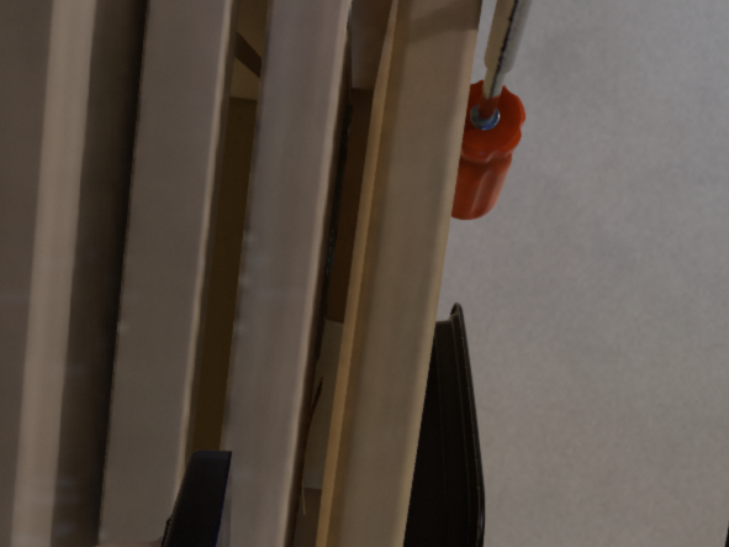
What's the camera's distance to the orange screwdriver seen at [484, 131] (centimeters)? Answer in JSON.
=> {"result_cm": 32.3}
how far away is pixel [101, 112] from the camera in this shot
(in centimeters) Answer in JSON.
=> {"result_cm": 23.3}
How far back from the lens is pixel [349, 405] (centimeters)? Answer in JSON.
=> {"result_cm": 25.6}
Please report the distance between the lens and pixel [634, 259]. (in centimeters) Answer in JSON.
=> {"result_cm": 80.3}
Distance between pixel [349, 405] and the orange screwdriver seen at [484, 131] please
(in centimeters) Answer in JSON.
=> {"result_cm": 12.1}
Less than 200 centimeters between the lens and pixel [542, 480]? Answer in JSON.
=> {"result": true}
